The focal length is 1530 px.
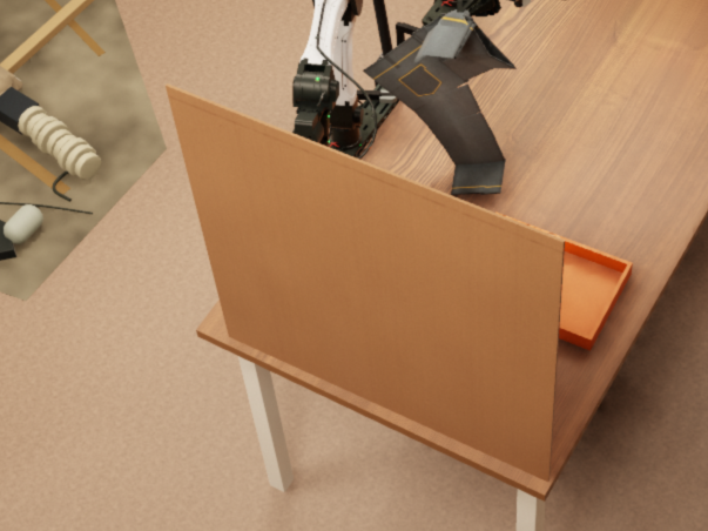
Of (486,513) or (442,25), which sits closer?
(442,25)

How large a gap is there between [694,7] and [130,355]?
5.485 ft

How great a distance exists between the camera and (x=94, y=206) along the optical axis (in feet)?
14.137

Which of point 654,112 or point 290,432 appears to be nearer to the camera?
point 654,112

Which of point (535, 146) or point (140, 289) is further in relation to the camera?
point (140, 289)

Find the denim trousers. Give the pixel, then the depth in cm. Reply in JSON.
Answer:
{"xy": [433, 73], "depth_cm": 306.1}

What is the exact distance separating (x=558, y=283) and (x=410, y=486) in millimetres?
1463

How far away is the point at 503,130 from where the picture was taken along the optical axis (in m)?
3.390

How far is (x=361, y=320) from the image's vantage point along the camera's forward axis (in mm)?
2772

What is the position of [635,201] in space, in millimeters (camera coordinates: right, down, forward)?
(599, -136, 3247)

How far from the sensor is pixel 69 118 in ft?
14.814

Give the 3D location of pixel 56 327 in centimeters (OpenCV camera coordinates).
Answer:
(-79.2, 16.4, 407.3)

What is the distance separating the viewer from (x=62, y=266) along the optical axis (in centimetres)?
419.3

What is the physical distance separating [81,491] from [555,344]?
5.525 feet

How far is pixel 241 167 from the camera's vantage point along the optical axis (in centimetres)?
258.6

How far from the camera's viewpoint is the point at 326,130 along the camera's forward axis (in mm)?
3009

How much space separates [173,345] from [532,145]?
118.4cm

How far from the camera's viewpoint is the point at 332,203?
2521mm
